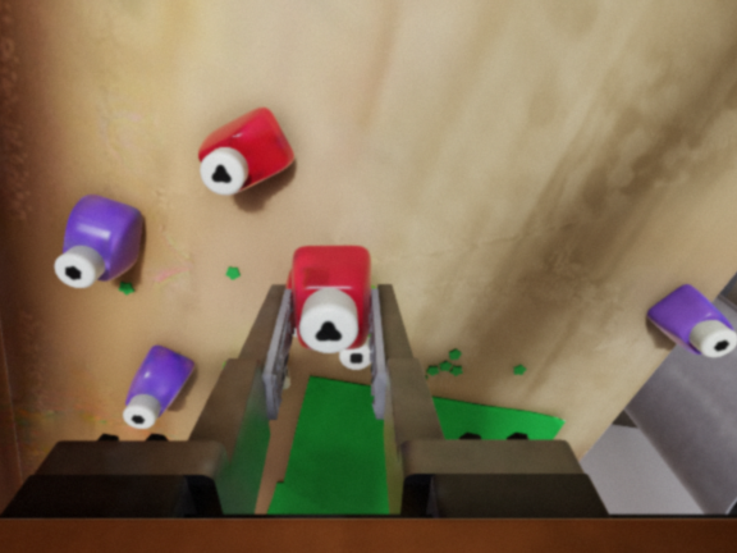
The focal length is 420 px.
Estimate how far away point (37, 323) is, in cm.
21.7
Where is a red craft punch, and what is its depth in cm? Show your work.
Location: (329, 295)
Edges: (293, 298), (369, 298)
Span in the image = 369 - 293 = 76 px
Physical span ≈ 2.2 cm
Distance from the camera = focal length × physical span / span in the image = 420 × 2.2 / 76 = 12.2 cm
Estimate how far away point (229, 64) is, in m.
0.160
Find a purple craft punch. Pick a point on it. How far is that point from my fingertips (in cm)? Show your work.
Where the fingertips would meet: pixel (332, 307), depth ≈ 13.4 cm
Purple craft punch: pixel (690, 324), depth ≈ 19.8 cm
Ahead = object depth - fingertip depth = 19.8 - 13.4 = 6.4 cm
Right of the fingertips ≈ 16.4 cm
Down from the fingertips ≈ 1.3 cm
Distance = √(ahead² + right² + down²) = √(6.4² + 16.4² + 1.3²) = 17.7 cm
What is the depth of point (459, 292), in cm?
21.1
